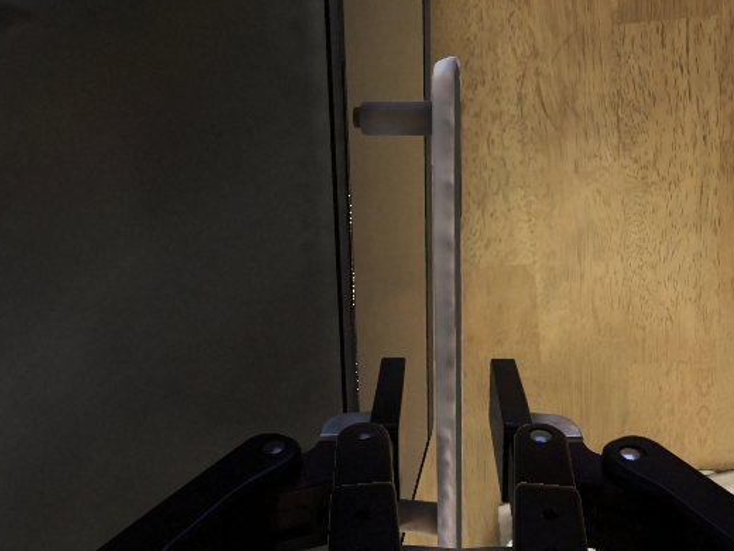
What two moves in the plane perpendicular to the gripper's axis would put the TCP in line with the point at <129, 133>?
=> 105 millimetres to the left; 73 millimetres up.
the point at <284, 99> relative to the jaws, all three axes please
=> 53 millimetres to the left; 84 millimetres up; 35 millimetres forward.
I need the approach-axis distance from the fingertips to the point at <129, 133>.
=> 36 millimetres.
